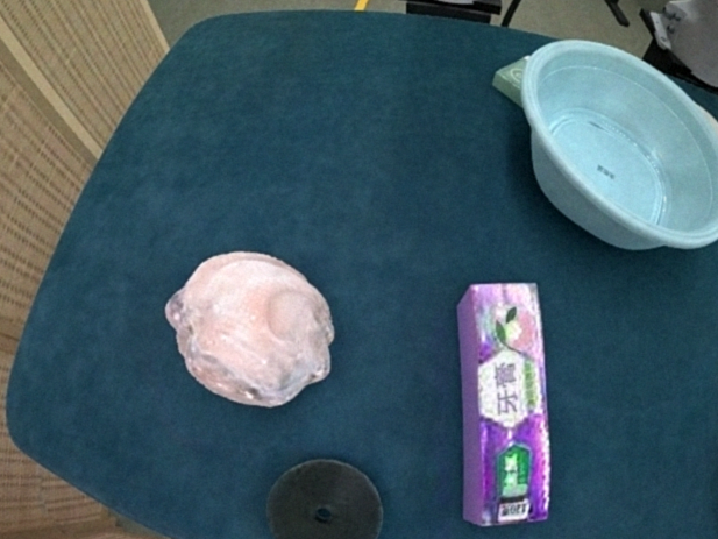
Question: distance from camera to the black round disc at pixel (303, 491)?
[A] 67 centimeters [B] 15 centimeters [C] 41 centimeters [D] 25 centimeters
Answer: D

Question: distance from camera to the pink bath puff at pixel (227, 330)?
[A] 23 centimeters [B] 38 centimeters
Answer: A

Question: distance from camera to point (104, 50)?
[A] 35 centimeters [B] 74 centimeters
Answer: B

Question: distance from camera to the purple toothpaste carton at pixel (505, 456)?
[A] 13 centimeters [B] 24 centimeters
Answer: B

